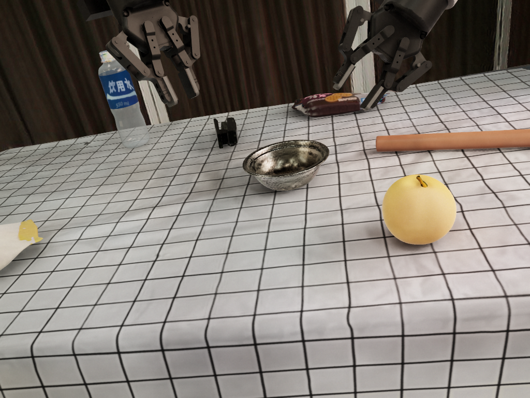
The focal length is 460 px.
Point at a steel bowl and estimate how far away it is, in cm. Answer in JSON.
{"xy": [268, 165], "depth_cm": 75.2}
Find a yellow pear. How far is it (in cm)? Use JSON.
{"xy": [418, 218], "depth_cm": 48.3}
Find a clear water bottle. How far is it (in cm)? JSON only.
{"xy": [122, 106], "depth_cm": 95.4}
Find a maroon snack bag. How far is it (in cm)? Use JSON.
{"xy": [324, 109], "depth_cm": 94.4}
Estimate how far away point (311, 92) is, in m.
1.14
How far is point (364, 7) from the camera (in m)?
1.03
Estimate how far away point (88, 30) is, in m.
1.09
